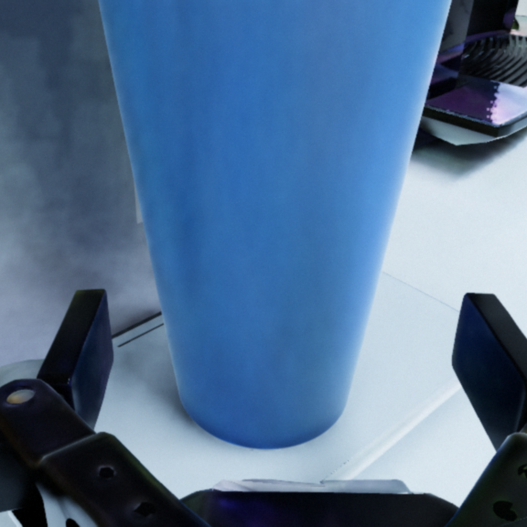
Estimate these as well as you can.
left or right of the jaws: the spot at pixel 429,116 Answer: Looks like right.
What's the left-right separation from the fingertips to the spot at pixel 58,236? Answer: My estimate is 0.070 m left.
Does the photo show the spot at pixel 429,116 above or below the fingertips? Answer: The spot at pixel 429,116 appears above the fingertips in the photo.
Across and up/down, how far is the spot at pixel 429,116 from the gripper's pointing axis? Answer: Move the gripper 0.110 m right and 0.019 m down.
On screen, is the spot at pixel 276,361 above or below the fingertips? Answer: In the picture, the spot at pixel 276,361 is below the fingertips.
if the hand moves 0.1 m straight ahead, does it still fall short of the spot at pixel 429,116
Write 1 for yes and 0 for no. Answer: 1
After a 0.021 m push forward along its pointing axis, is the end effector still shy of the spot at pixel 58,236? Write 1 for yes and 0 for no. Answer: 1
